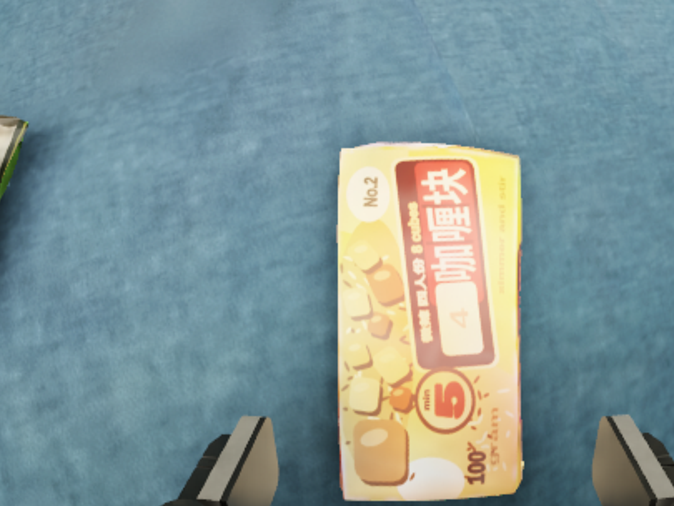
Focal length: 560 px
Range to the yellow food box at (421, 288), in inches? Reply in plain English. Somewhere near 9.0 in.
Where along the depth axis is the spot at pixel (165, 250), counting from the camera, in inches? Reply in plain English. About 9.9 in from the camera.
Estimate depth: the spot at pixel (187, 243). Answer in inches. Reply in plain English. It's 9.9 in away.
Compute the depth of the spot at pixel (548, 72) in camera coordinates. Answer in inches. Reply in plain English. Approximately 10.4 in.
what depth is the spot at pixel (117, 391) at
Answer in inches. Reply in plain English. Looks like 9.5 in.
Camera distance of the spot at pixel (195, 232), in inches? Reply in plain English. Depth: 9.9 in.
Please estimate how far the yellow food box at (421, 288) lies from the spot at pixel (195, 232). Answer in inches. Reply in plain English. Straight line: 4.2 in.
